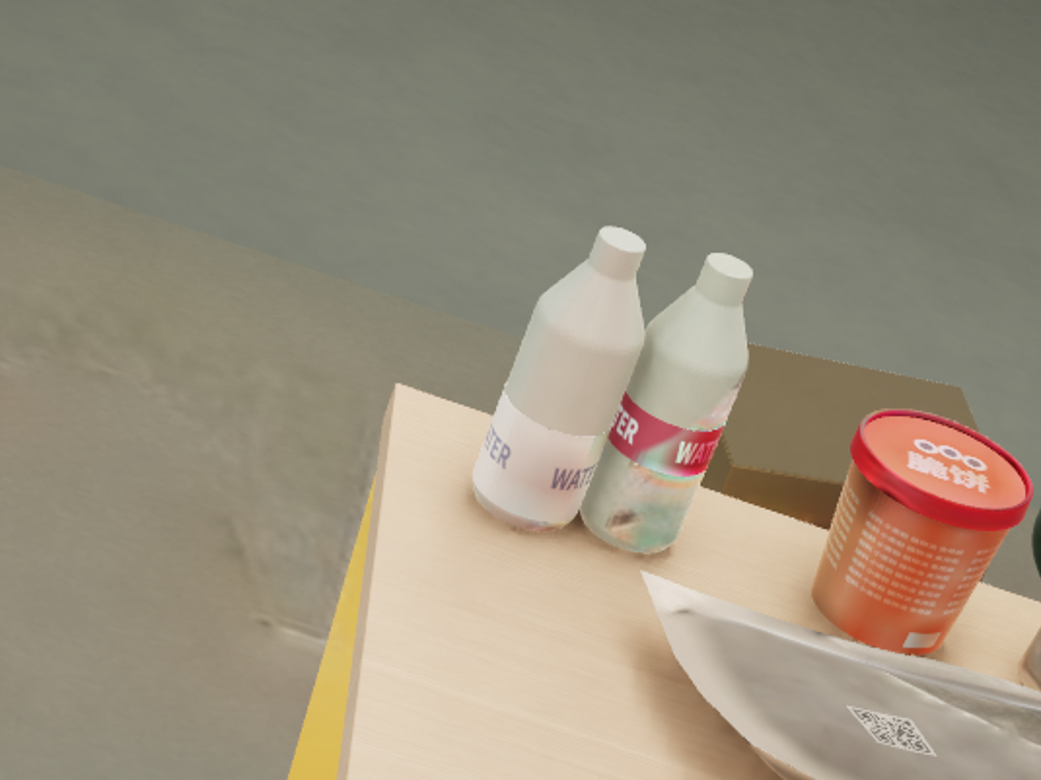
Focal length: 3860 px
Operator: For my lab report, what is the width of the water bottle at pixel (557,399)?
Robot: 0.06 m
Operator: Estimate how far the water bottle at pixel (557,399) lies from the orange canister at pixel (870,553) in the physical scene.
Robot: 0.19 m
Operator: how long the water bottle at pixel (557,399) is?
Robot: 0.15 m
